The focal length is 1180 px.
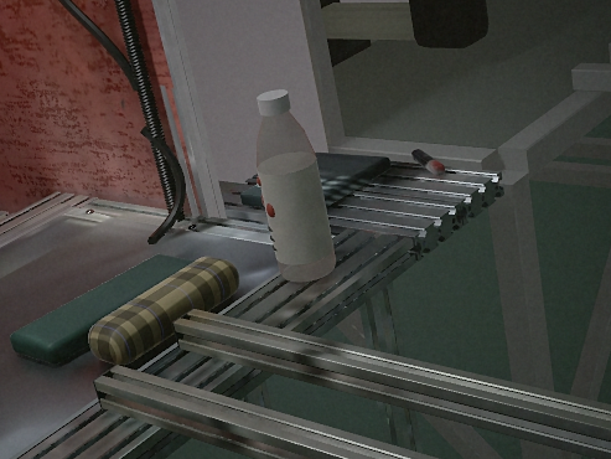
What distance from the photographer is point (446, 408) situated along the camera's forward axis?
92.8 cm

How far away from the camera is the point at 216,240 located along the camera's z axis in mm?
1346

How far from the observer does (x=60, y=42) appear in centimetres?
146.3

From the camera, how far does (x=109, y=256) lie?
1363mm

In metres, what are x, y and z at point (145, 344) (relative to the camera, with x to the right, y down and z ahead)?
(-0.151, 0.108, 1.105)

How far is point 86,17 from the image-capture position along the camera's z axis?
1.374 m

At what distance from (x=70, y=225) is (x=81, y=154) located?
0.365 feet

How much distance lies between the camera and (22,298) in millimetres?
1300

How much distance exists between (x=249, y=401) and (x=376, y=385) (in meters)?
0.575

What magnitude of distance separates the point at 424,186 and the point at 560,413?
1.835 feet

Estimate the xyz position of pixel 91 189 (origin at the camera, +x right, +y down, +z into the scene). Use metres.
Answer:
(-0.286, -0.054, 1.564)

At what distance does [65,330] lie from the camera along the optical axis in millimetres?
1149

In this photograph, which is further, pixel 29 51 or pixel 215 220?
pixel 29 51

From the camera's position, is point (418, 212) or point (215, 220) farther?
point (215, 220)

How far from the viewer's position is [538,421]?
87.1cm

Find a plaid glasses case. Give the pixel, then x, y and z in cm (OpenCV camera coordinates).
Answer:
(131, 341), at (-16.2, 10.4, 109.2)

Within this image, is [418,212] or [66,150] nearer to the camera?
[418,212]

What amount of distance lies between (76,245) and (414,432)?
1.509 feet

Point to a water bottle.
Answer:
[290,232]
